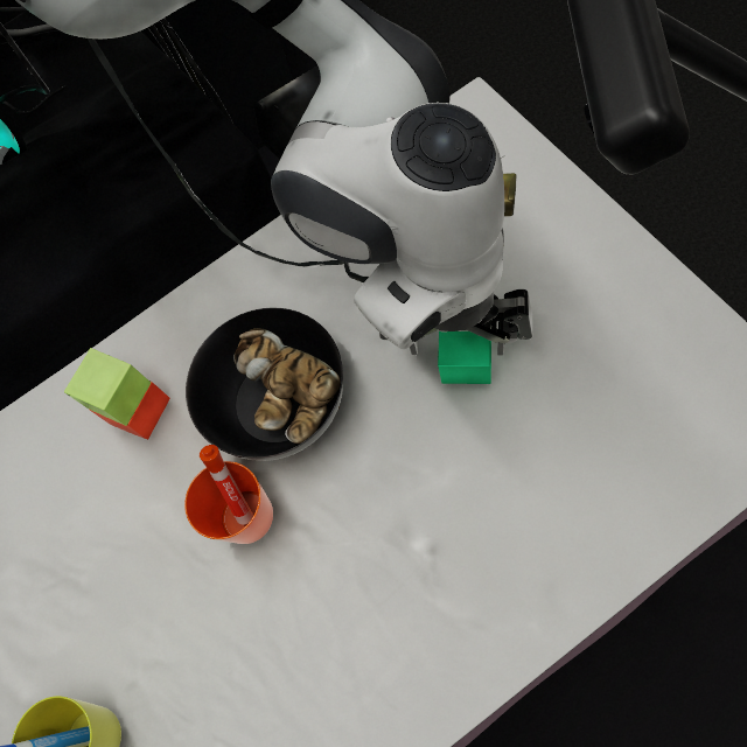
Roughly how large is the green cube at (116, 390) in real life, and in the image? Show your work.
Physical span ≈ 7.2 cm
Endpoints: (78, 368), (139, 403)
Apparent span = √((139 − 78)² + (403 − 368)²) = 70 px
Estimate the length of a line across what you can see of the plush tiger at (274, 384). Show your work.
Physical span ≈ 11.4 cm
Endpoints: (233, 361), (325, 414)
Apparent span = √((325 − 233)² + (414 − 361)²) = 106 px
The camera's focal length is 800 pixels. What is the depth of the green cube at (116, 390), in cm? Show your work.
Depth = focal length × physical span ÷ apparent span = 800 × 7.2 ÷ 70 = 82.3 cm
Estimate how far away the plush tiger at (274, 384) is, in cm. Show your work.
Depth = focal length × physical span ÷ apparent span = 800 × 11.4 ÷ 106 = 86.0 cm
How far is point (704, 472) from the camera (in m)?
0.80
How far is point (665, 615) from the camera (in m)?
1.66
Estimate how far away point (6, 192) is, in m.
0.95
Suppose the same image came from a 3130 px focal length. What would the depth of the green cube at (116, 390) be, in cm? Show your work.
Depth = focal length × physical span ÷ apparent span = 3130 × 7.2 ÷ 70 = 321.9 cm
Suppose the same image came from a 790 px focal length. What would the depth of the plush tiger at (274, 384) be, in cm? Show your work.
Depth = focal length × physical span ÷ apparent span = 790 × 11.4 ÷ 106 = 85.0 cm
